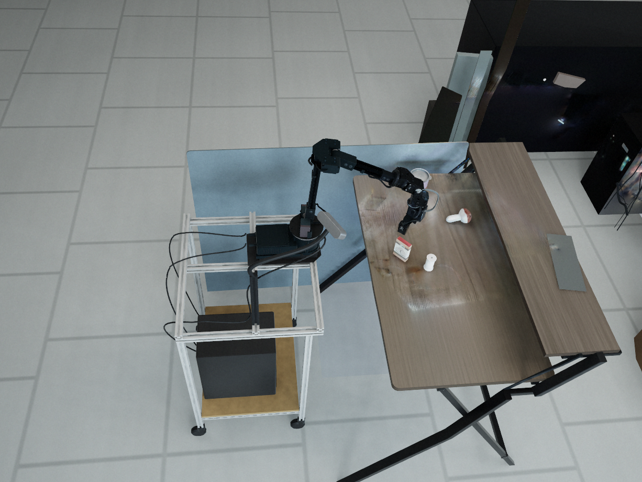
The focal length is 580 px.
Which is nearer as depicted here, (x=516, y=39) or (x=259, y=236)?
(x=259, y=236)

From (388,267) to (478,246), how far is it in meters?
0.314

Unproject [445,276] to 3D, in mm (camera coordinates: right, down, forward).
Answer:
(379, 107, 1756)

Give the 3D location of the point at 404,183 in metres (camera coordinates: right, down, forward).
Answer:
(0.226, -0.155, 1.563)

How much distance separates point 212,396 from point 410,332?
2.618 feet

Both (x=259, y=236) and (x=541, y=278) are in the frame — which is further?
(x=259, y=236)

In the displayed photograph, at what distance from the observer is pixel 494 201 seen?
5.830 ft

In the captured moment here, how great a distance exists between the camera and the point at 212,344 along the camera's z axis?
6.019 feet

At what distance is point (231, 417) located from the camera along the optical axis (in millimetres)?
2024

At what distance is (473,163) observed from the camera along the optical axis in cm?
189.4

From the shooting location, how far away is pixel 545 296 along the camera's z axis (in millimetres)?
1558

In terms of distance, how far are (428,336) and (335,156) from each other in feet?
1.850

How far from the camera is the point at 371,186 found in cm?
198.6

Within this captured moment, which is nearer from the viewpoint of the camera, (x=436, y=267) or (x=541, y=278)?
(x=541, y=278)

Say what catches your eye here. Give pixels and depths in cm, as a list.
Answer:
- flat grey sheet [565, 256]: 165.0 cm

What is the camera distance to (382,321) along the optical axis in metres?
1.638

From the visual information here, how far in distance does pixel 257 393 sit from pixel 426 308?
2.366 feet

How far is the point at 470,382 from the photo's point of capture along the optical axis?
1534mm
